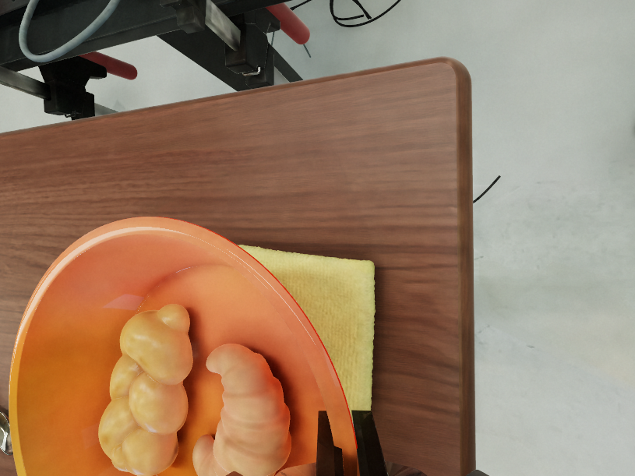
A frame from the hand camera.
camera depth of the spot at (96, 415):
177 millimeters.
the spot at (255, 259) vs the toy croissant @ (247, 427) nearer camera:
The spot at (255, 259).
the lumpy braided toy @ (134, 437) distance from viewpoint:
152 millimeters.
